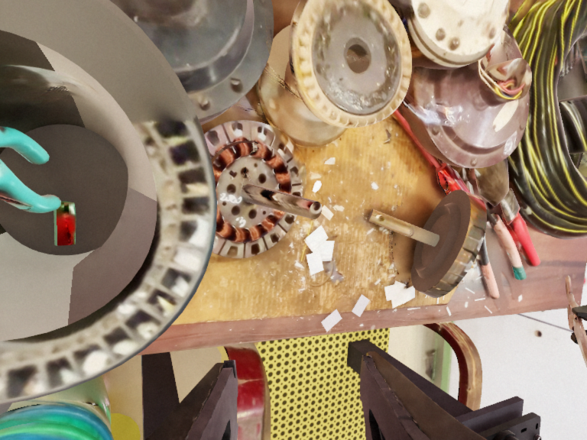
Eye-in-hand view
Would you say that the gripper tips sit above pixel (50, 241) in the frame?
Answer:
Nope
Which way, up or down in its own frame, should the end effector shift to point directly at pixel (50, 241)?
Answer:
Down
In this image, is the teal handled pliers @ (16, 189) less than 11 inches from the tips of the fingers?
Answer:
Yep
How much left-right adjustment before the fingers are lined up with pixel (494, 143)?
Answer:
10.0 inches to the right
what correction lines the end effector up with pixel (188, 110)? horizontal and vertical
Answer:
1.8 inches to the left / 2.6 inches up
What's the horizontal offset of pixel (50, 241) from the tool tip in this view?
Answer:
7.4 inches to the left
